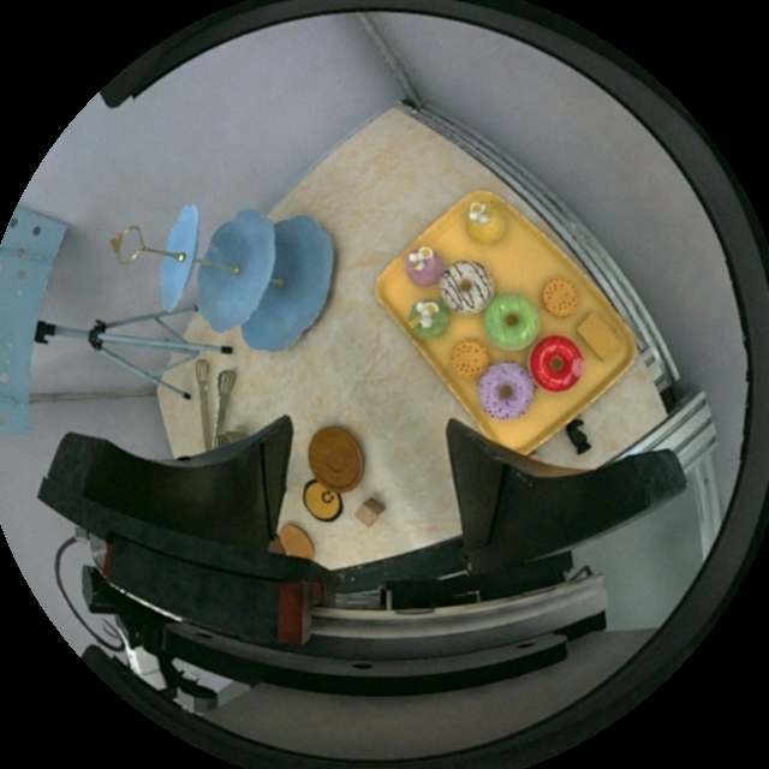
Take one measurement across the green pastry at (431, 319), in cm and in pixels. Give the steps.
Actual size ≈ 5.1 cm
Endpoints: (415, 303), (444, 332)
Size in pixels = √((444 - 415)² + (332 - 303)²) = 41 px
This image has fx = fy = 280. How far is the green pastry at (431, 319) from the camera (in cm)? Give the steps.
Distance = focal length × actual size / size in pixels = 280 × 5.1 / 41 = 34.8 cm
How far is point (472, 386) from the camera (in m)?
0.341
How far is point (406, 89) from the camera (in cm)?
33.9
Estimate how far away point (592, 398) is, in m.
0.265
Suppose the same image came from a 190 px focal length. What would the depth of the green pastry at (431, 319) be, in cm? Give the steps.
Distance = focal length × actual size / size in pixels = 190 × 5.1 / 41 = 23.6 cm
